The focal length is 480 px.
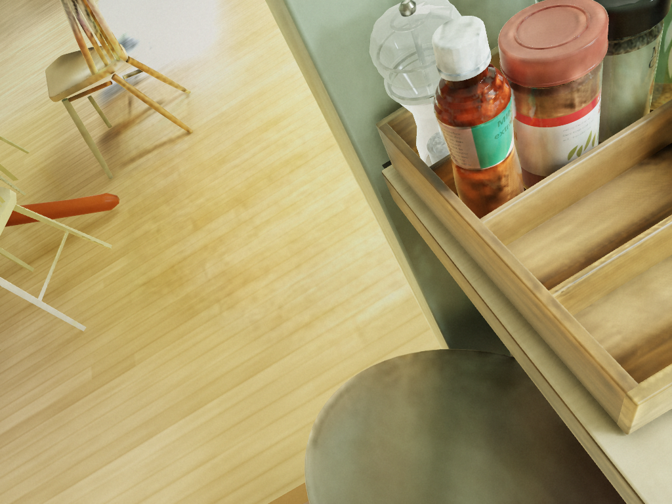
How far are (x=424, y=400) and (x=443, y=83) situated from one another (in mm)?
434

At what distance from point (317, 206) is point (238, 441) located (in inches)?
33.10

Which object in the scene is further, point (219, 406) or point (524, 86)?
point (219, 406)

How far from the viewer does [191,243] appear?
191.9 centimetres

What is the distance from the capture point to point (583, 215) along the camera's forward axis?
0.321 metres

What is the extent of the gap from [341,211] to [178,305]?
2.258ft

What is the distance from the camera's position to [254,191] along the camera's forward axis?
195.2 centimetres

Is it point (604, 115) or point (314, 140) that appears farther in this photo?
point (314, 140)

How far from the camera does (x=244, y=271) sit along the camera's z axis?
1725 millimetres

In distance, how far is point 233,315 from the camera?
5.339 feet

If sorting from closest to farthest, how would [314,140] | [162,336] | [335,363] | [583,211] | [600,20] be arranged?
[600,20] < [583,211] < [335,363] < [162,336] < [314,140]

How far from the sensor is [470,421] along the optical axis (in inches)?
22.11

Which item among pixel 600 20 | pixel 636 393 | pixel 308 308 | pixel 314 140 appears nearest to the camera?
pixel 636 393

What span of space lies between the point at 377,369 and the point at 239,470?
2.818ft

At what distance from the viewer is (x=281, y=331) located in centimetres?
151.9

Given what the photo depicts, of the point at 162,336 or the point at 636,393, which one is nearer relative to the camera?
the point at 636,393

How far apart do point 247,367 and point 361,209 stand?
2.145 feet

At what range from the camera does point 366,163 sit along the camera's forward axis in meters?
0.424

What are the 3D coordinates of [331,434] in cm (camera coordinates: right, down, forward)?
(-0.6, 23.6, 62.0)

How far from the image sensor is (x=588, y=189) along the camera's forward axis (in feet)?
1.061

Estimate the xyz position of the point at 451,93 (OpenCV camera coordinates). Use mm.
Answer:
(63, -86, 262)

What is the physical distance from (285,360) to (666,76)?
1273 millimetres

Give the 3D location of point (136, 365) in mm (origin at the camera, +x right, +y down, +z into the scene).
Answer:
(-695, 394, 1670)
